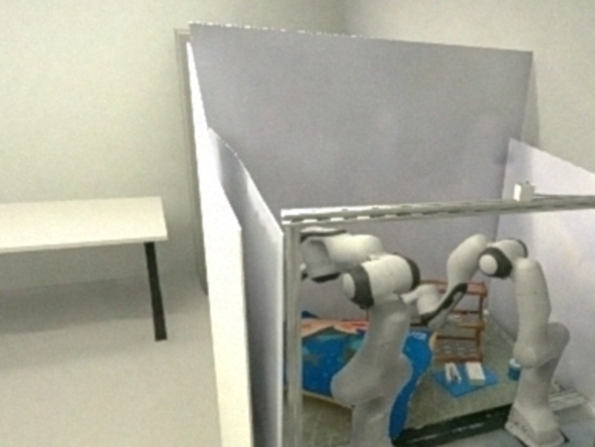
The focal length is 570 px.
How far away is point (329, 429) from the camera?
6.434ft

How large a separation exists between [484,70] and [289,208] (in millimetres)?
968

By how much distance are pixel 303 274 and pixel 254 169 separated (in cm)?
50.9

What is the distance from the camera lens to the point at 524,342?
67.72 inches

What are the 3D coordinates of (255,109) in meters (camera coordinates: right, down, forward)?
(-0.133, -0.403, 2.200)

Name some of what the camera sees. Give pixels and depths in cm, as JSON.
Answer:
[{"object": "brown wooden shelf rack", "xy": [456, 345], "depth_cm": 237.0}]

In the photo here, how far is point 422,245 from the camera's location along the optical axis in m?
2.520

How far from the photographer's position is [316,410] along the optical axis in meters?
2.060

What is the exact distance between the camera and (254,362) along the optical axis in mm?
1863

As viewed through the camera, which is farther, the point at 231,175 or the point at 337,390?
the point at 231,175

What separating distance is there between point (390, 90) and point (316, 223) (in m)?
1.167

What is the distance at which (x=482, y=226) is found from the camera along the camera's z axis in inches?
100.58

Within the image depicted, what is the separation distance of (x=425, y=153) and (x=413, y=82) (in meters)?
0.293

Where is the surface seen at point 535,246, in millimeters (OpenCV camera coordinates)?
(994, 91, 2290)

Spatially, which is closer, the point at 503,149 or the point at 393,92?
the point at 393,92

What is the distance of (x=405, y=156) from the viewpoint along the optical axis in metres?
2.358

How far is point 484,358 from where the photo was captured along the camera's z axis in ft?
7.572

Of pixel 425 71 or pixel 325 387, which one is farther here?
pixel 425 71
